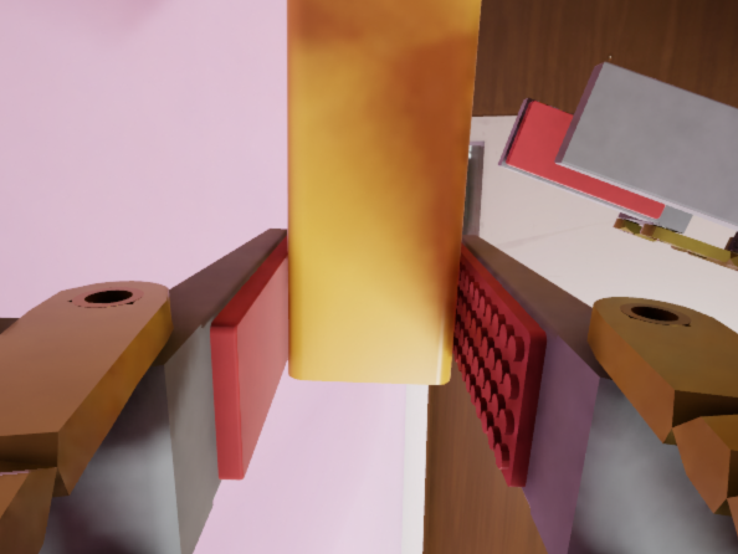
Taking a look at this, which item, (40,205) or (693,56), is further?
(693,56)

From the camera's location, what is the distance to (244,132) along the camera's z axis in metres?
0.313

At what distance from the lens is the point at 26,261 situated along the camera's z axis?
0.173 metres

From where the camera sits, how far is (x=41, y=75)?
174 millimetres

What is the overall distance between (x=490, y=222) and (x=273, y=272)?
0.921 metres

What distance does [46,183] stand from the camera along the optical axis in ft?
0.587

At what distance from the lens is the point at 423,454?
104.4cm

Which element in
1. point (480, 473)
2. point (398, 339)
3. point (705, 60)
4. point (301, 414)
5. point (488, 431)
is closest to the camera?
point (488, 431)

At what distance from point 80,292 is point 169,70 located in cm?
23.4

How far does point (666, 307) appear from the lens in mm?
47

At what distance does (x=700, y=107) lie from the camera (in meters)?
0.104

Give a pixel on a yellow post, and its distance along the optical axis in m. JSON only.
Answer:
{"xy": [414, 52], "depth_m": 0.077}

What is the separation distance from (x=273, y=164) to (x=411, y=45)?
0.296 m

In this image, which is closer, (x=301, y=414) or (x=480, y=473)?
(x=301, y=414)

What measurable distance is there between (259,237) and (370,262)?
1.01 inches

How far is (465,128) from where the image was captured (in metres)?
0.081

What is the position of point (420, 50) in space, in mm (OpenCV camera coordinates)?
(8, -37, 77)

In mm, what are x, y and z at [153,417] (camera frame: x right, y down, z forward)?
(-19, 13, 42)
